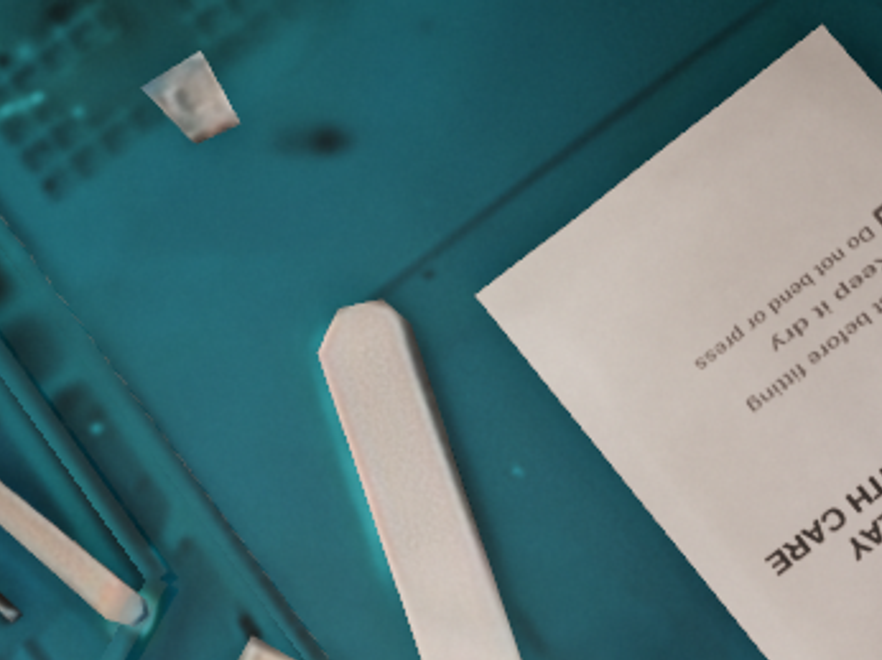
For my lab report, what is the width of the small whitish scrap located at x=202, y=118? It's about 0.013m across.
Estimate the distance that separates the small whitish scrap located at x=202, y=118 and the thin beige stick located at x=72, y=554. Approximately 0.098m.
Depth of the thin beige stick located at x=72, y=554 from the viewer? 0.463m or so.
